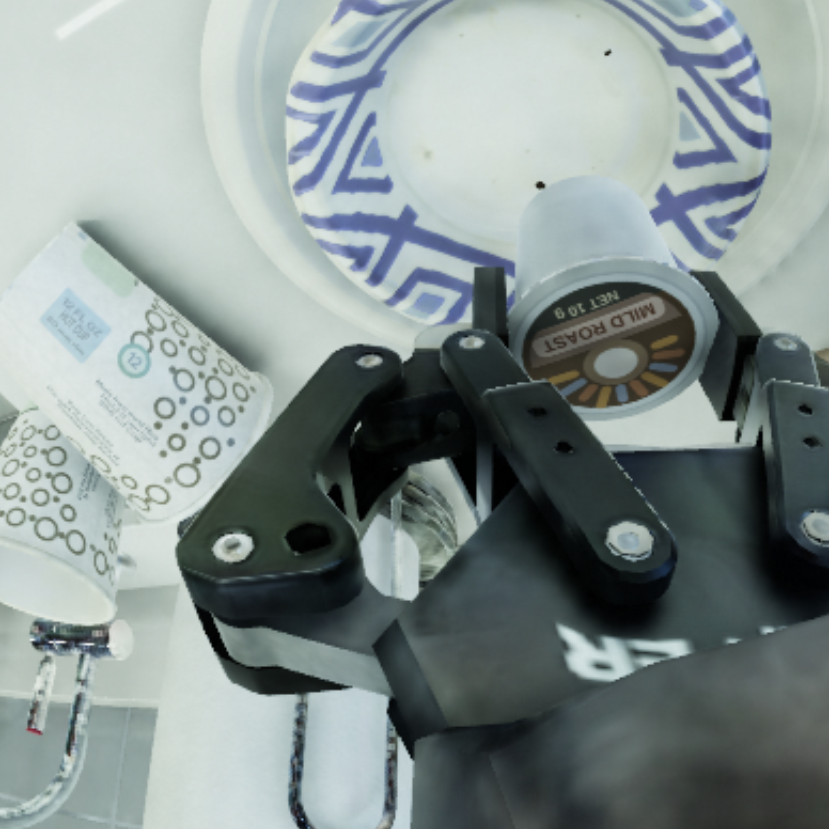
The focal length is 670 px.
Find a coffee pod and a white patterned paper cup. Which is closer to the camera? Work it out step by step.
Coffee pod: pixel (622, 285), depth ≈ 13.5 cm
White patterned paper cup: pixel (90, 383), depth ≈ 22.4 cm
Depths: 13.5 < 22.4
Closer to the camera: coffee pod
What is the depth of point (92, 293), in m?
0.223
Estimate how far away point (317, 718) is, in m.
0.254
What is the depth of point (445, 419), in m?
0.129
